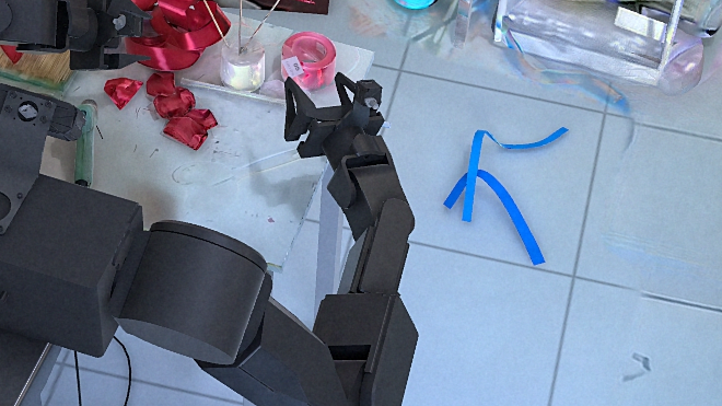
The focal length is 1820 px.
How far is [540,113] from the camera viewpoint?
11.373ft

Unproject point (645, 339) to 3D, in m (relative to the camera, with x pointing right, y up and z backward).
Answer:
(0.495, -0.238, -3.150)

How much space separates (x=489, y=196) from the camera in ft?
10.93

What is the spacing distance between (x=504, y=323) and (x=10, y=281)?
5.060 feet

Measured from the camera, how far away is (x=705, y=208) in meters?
3.34

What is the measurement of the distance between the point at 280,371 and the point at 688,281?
5.004 feet

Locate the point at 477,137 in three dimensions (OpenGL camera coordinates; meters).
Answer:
(0.212, 0.120, -3.311)

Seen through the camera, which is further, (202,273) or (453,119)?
(453,119)

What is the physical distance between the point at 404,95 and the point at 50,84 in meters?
1.11

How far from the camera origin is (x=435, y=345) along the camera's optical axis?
3.12m

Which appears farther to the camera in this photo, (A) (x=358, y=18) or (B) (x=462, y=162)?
(A) (x=358, y=18)

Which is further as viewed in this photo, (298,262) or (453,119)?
(453,119)

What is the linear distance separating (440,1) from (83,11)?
143.7 centimetres

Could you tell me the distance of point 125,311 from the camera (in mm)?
1729

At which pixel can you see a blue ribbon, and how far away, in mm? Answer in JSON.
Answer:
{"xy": [504, 196], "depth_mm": 3270}

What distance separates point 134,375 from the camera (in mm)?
3050

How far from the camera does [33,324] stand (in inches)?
70.03

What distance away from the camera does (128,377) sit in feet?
10.00

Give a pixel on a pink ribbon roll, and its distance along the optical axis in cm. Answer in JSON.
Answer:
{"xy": [314, 77], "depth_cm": 248.8}
